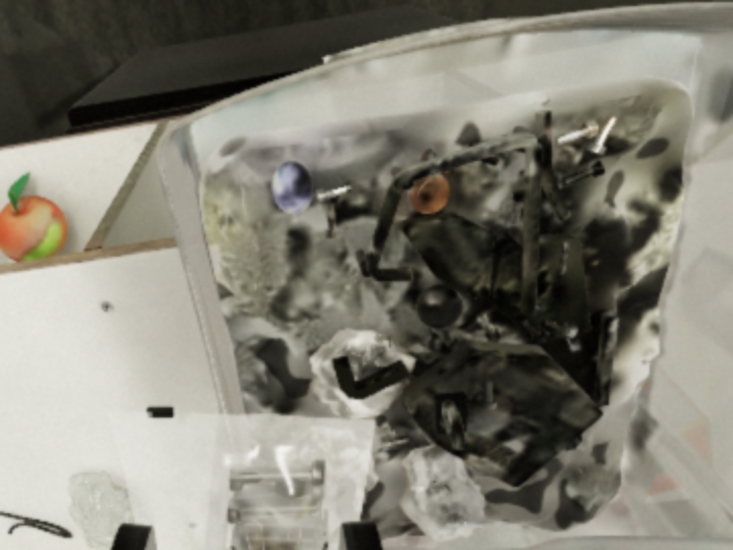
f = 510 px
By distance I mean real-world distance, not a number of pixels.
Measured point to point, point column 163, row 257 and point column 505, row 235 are 0.192 m apart.
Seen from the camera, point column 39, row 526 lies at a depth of 0.376 m.
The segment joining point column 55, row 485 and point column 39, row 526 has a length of 0.054 m.
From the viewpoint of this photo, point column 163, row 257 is 0.276 m away.
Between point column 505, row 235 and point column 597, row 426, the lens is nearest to point column 505, row 235.
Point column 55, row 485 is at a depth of 0.357 m.
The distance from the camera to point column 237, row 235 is 0.143 m.
